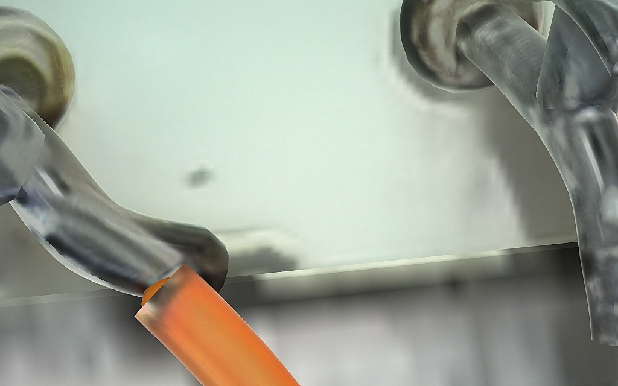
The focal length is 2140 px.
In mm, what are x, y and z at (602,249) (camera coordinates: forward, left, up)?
(550, -75, -15)

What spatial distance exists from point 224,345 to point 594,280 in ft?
0.325

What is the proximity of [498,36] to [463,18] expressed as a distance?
23 mm

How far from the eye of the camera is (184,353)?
0.573 m

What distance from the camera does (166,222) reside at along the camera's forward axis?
0.581m

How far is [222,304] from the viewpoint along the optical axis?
22.66 inches

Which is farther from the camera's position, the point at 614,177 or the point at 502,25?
the point at 502,25

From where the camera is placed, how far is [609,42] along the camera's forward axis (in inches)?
20.87

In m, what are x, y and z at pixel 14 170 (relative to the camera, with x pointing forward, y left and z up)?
(0.569, 0.078, 0.006)

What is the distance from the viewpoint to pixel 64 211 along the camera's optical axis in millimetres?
566

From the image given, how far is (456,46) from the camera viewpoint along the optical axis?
2.067 feet

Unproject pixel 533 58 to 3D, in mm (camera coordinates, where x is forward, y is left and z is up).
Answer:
(587, -62, 37)

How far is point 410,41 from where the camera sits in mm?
634

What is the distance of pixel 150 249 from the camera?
57.2 cm

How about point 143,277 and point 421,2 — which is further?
point 421,2

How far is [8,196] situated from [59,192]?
0.59 inches

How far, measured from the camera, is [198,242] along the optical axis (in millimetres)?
581

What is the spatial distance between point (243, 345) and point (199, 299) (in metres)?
0.017

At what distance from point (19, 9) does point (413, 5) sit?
116mm

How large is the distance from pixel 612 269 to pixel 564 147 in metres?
0.036
